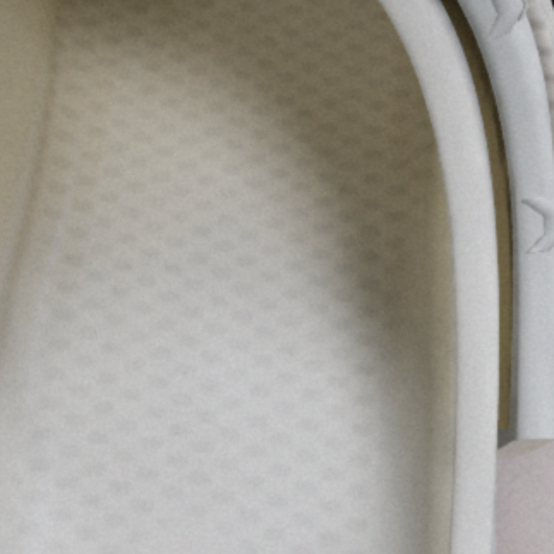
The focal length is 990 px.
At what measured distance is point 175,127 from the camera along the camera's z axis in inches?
6.56

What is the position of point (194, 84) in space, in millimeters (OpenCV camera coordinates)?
(-14, -33, 169)

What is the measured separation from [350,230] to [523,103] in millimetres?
58

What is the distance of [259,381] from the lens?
155mm

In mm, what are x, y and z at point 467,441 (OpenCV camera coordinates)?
(23, 20, 123)

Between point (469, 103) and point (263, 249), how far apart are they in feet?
0.20

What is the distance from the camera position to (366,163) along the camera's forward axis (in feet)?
0.54

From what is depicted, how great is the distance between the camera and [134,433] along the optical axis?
0.15 m

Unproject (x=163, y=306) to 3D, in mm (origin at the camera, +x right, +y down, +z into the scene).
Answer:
(-18, 4, 158)

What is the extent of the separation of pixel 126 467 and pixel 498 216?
0.07m

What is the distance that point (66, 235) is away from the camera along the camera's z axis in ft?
0.52

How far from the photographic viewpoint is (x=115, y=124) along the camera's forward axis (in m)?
0.17

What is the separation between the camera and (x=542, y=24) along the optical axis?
0.11 metres

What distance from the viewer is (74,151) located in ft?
0.53

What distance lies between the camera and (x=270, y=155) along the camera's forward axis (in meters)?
0.17
